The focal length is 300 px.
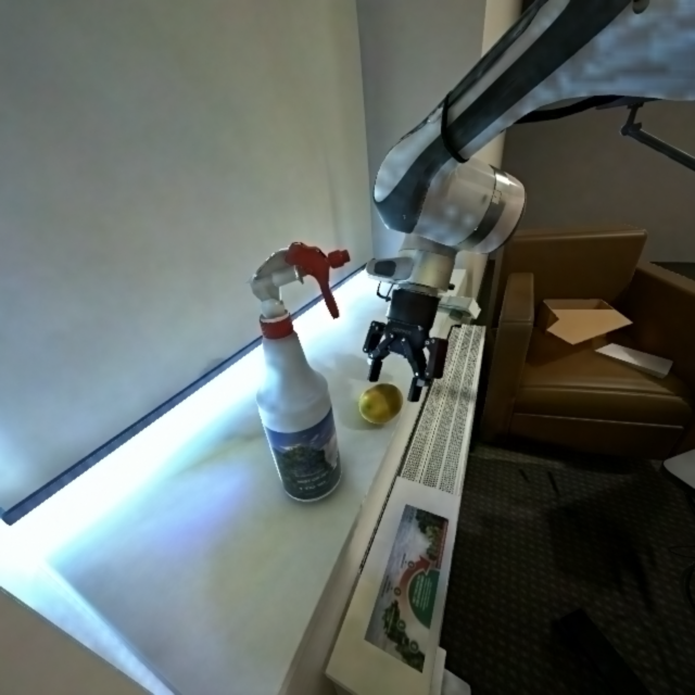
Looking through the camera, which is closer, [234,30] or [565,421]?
[234,30]

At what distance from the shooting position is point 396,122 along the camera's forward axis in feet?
3.526

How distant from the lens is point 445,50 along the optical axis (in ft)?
3.050

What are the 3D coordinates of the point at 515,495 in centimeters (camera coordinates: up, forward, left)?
(-58.8, 117.4, -66.6)

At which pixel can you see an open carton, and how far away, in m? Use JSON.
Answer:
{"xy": [588, 325], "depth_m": 1.154}

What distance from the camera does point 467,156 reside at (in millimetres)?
263

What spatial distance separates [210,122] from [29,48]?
244mm

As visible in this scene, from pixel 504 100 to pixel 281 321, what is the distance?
0.249m

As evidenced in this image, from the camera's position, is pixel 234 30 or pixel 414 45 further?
pixel 414 45

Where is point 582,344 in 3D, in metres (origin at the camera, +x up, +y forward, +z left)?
(0.012, 1.269, -1.009)

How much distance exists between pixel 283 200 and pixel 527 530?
1.340 m

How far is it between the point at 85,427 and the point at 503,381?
1.158 metres

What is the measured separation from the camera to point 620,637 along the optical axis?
31.62 inches

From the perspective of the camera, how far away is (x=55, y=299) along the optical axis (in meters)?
0.379

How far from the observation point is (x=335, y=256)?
10.50 inches

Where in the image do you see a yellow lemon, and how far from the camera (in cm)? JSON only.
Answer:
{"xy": [383, 407], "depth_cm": 46.6}

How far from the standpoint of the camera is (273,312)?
0.947 feet

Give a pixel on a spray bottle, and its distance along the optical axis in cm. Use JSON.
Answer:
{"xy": [295, 455], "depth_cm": 34.3}

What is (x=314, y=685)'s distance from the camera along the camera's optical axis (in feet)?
1.183

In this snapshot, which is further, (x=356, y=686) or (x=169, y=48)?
(x=169, y=48)
